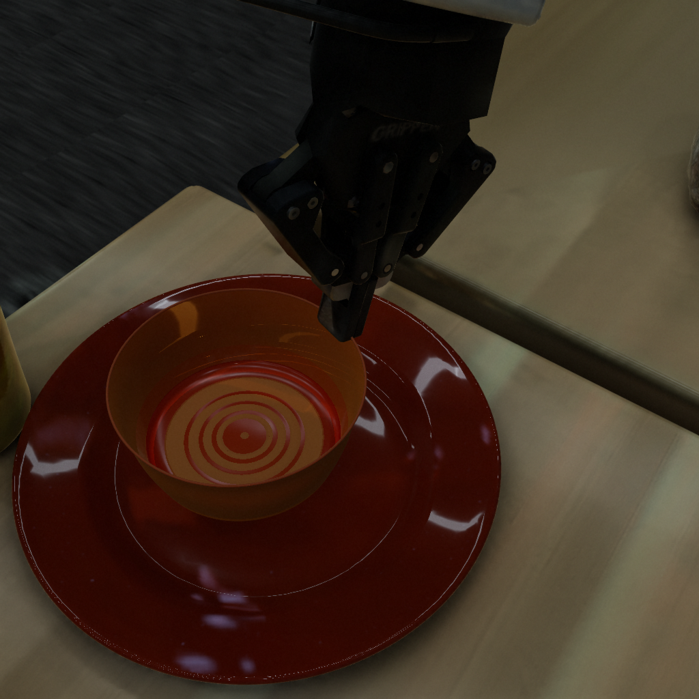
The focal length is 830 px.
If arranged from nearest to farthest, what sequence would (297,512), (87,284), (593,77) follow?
(297,512), (87,284), (593,77)

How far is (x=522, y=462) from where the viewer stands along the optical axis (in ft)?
1.560

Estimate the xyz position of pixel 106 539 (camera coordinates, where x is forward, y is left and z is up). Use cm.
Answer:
(42.0, 12.3, -9.6)

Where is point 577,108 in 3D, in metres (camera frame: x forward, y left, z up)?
(0.716, -0.197, 0.208)

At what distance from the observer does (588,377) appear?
556 mm

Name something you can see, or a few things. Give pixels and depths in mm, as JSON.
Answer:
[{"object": "orange bowl", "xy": [212, 409], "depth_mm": 425}]

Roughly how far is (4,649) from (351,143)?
0.288m

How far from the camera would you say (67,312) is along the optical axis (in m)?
0.542

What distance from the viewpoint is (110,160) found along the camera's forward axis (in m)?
2.166

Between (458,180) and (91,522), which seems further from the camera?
(91,522)

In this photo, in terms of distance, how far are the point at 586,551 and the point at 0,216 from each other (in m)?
1.901

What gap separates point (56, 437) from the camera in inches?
17.74

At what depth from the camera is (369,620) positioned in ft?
1.271

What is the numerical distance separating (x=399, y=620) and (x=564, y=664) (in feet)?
0.282

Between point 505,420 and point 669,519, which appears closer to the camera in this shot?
point 669,519

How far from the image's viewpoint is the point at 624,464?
0.477m

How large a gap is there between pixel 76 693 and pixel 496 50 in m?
0.332

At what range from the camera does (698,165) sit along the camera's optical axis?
0.594 m
